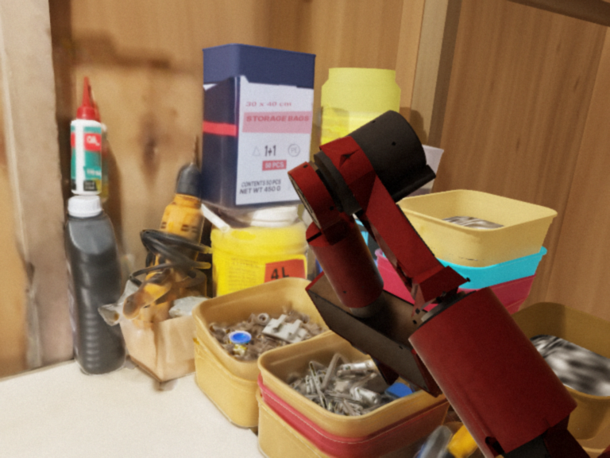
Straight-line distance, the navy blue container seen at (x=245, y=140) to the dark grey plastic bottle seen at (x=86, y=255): 27.7 cm.
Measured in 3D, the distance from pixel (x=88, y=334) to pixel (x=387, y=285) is 40.7 cm.
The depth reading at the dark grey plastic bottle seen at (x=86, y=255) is 70.6 cm.
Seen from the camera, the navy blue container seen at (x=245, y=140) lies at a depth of 78.1 cm.
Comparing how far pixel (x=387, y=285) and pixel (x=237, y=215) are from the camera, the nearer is pixel (x=387, y=285).
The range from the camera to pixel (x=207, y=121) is 82.0 cm.
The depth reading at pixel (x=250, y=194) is 80.2 cm.
